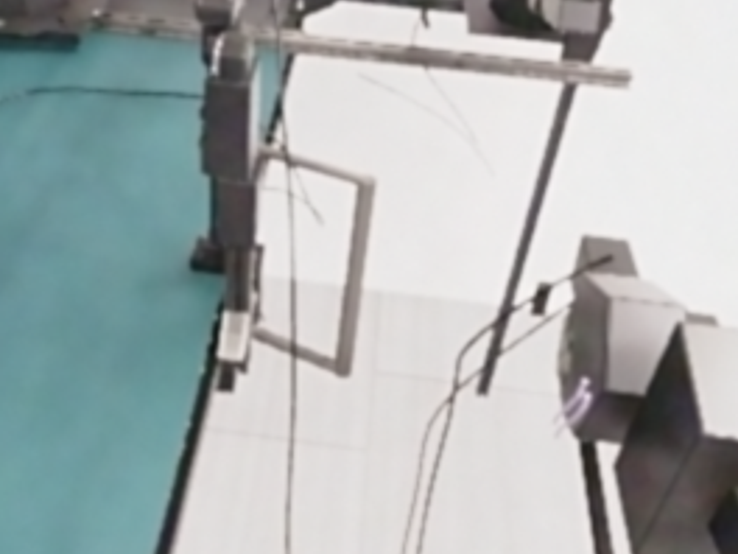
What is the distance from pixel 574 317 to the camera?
0.52 m

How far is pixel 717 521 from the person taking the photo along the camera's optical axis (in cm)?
41.8

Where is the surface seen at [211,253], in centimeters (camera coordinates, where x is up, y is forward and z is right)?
(2.2, 74.9, -13.4)

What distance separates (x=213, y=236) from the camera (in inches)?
29.15

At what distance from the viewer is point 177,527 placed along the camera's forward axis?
0.61m

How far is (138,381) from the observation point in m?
0.68

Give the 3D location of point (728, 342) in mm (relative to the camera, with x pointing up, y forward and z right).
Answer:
(-27, 417, 154)

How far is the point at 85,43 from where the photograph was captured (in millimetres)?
1019

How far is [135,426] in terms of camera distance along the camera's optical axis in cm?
65.4

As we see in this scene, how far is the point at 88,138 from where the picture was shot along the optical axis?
89.0cm

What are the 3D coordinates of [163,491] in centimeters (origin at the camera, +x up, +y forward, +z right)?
(-14.1, 62.0, -14.2)

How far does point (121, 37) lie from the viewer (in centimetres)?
103.6
